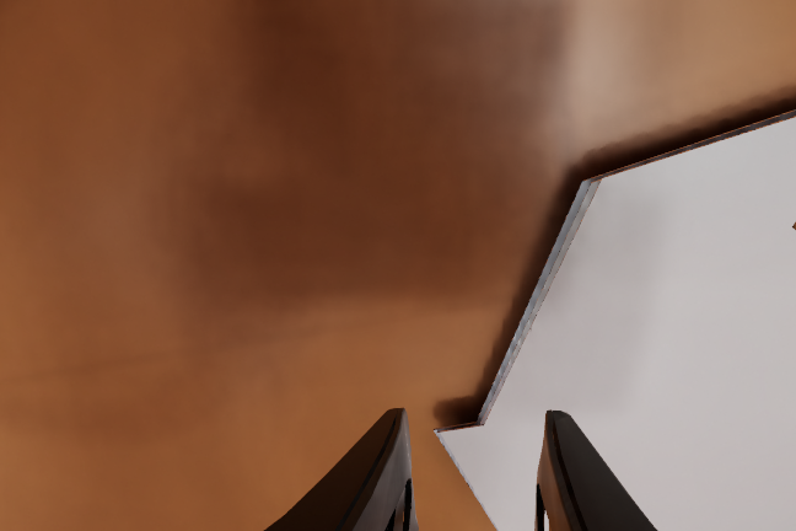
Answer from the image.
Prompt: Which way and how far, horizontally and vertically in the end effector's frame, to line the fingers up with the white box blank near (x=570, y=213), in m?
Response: It's 0.021 meters right and 0.028 meters up.

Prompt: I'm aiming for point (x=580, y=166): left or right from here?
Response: Hmm, right.

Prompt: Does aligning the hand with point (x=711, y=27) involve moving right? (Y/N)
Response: Y

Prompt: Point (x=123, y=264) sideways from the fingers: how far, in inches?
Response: Roughly 3.7 inches left.

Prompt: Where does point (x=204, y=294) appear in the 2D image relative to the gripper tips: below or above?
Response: Point (x=204, y=294) appears above the gripper tips in the 2D image.

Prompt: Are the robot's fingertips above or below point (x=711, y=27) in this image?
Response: In the image, the robot's fingertips are below point (x=711, y=27).

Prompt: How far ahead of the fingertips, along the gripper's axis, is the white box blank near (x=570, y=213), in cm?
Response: 4.3 centimeters ahead.

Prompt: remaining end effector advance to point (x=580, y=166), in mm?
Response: 51 millimeters more.

